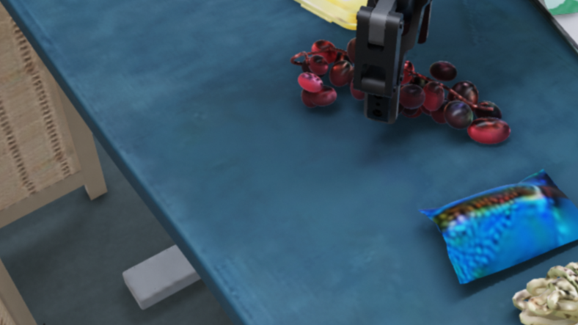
Question: The blue packet at <502, 217> — how wide is it in reality? Tell me briefly.
Answer: 48 mm or so.

Question: Where along the depth axis is the dark red grapes at <419, 93>, counting from the camera? Tell me briefly.
Answer: Roughly 564 mm.

Question: what depth is the blue packet at <502, 217> at
Tell me briefly.
Answer: Close to 507 mm.

